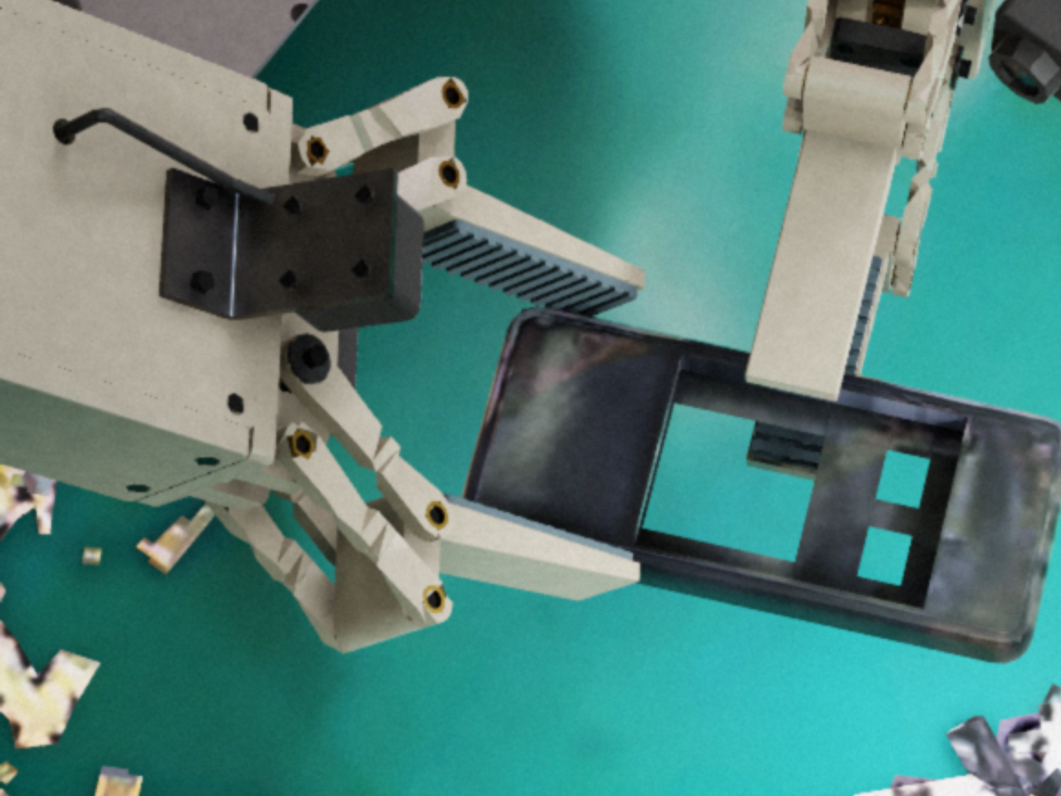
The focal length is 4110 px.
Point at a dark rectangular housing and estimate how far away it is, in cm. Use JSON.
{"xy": [560, 387], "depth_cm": 91.8}
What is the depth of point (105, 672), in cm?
109.9
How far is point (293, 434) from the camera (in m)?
0.829
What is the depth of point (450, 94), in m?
0.886
